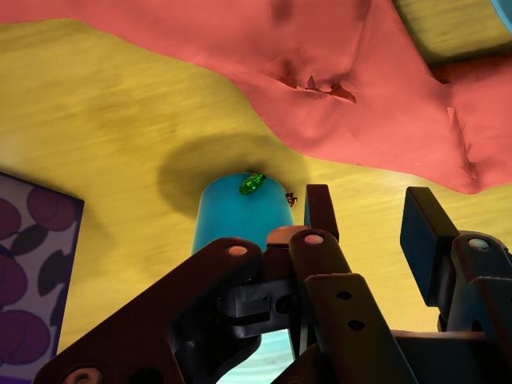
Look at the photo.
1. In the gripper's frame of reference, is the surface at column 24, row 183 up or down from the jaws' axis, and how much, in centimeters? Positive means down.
5.2
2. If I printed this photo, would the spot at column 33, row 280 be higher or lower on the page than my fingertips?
lower
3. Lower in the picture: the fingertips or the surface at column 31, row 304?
the surface at column 31, row 304
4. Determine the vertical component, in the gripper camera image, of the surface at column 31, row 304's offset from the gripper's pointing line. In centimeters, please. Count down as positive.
10.2
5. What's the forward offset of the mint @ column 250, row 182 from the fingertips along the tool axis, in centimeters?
14.1
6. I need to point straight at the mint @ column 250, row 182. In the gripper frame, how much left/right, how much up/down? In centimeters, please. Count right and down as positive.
(-4.6, 4.6)
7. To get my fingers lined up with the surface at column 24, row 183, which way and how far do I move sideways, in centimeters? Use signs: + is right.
-19.2
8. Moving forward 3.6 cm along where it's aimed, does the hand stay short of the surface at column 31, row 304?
yes
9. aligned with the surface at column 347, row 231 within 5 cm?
no
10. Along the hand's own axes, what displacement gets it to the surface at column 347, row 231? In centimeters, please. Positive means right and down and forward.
(2.6, 11.7, 21.2)
